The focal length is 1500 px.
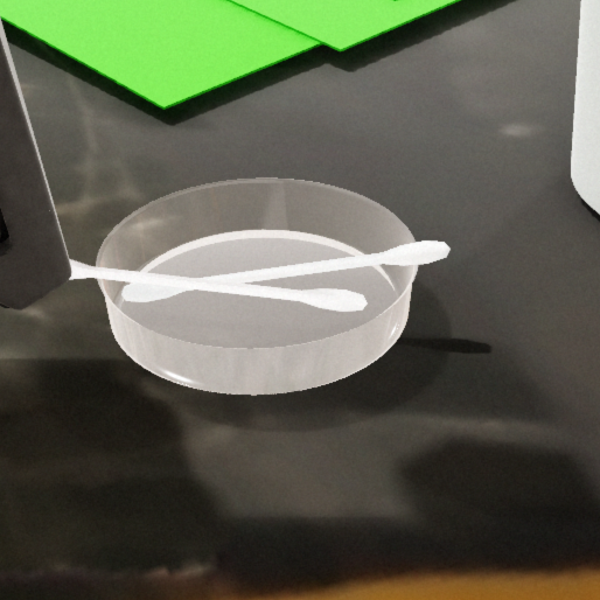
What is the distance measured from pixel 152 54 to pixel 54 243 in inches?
6.03

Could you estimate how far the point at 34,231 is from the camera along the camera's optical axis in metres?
0.31

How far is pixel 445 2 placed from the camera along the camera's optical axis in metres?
0.48

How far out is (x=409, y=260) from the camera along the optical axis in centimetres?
32.7

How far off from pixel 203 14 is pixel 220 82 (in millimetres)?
47

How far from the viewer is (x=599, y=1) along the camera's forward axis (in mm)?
348

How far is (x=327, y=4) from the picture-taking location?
0.47 metres

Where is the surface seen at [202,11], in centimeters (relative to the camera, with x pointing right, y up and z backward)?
(-3.1, 9.1, -47.4)

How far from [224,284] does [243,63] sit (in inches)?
5.24

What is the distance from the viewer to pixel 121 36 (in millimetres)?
459

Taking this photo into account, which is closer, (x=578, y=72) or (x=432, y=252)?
(x=432, y=252)

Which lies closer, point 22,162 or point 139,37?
point 22,162

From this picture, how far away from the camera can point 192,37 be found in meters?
0.46

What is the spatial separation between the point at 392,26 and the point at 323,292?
154mm

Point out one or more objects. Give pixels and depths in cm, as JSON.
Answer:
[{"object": "white cotton swab", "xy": [322, 299], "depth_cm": 33.3}]

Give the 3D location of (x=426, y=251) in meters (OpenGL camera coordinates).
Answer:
(0.027, 0.010, -0.325)

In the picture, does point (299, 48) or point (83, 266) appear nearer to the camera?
point (83, 266)

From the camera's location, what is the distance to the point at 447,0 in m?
0.48
